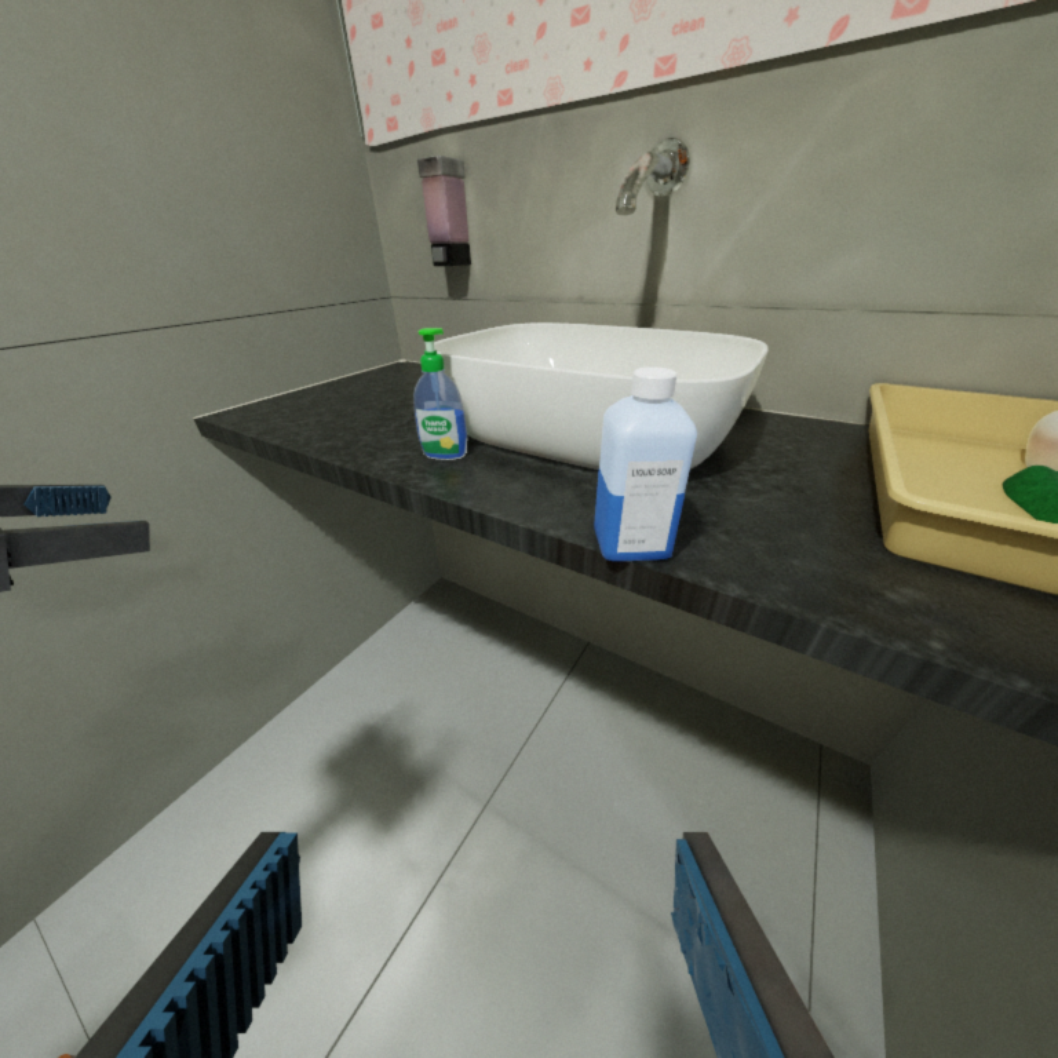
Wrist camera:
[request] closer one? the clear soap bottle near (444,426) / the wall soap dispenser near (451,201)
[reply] Looks like the clear soap bottle.
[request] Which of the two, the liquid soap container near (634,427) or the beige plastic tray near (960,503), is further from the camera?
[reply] It would be the beige plastic tray.
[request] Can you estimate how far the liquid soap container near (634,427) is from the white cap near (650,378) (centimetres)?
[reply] About 4 cm apart.
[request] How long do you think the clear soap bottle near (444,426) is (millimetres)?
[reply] That's around 114 mm.
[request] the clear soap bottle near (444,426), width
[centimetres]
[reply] It's about 7 cm across.
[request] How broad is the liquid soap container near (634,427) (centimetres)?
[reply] It measures about 8 cm.
